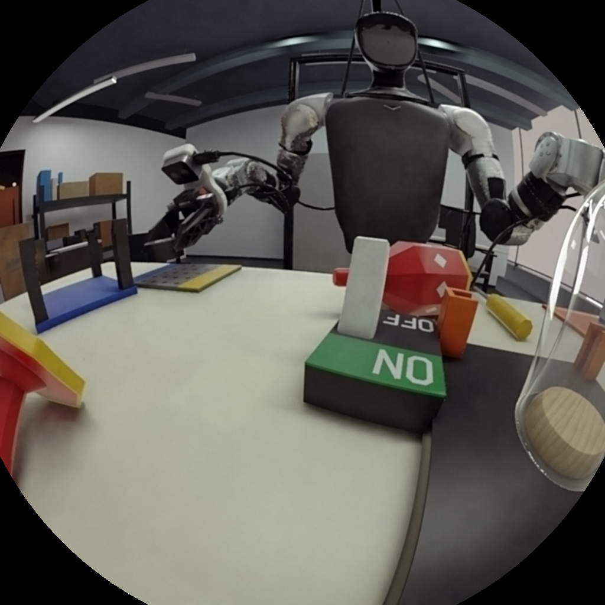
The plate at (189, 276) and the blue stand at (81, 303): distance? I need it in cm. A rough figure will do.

13 centimetres

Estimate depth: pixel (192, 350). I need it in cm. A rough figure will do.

12 centimetres

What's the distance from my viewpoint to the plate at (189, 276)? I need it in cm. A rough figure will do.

24 centimetres

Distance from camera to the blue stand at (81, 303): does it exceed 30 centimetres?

no

